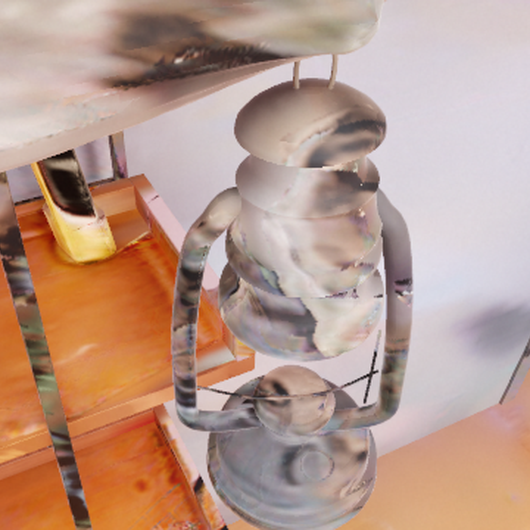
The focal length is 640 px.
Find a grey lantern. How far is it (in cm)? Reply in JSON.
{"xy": [314, 261], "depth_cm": 33.1}
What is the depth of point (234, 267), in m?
0.36
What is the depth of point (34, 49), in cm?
20.0
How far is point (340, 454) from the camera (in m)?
0.48
